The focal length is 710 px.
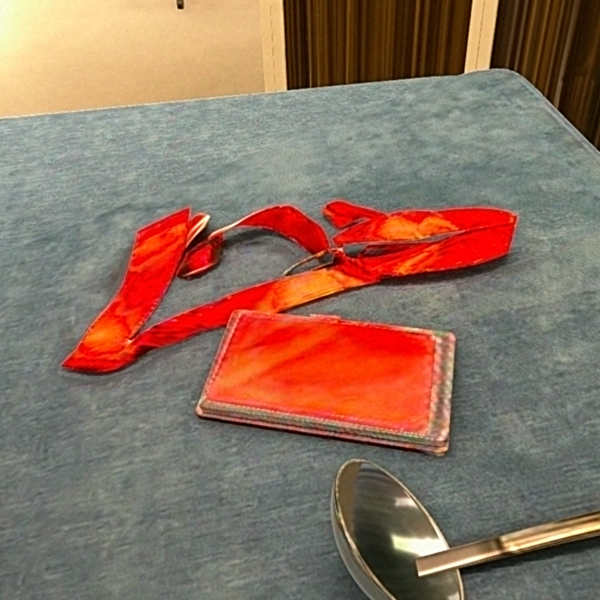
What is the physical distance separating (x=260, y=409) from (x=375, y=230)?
0.160 meters

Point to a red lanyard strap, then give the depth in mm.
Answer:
(106,333), 416 mm

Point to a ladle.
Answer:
(403, 556)

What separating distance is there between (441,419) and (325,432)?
5.7cm

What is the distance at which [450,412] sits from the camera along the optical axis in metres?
0.353

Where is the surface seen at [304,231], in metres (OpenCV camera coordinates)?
(0.003, -0.047, 0.483)

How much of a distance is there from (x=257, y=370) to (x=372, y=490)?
4.04 inches

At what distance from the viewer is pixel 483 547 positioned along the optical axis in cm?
29.6

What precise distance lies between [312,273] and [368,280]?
0.036 meters

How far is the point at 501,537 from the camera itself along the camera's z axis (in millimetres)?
299

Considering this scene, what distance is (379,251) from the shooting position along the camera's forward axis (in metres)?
0.474

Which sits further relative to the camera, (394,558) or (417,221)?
(417,221)

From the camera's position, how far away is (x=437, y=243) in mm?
461

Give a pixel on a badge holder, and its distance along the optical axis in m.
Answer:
(291,394), 0.365 m

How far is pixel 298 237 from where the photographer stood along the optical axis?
485 millimetres

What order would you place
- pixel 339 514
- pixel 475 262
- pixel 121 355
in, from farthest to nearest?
1. pixel 475 262
2. pixel 121 355
3. pixel 339 514

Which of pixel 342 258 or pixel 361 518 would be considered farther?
pixel 342 258

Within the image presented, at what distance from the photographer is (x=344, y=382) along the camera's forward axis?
0.371 m

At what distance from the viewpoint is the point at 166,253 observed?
0.474m

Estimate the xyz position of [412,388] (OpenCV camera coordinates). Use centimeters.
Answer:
(5.8, 4.6, 36.6)
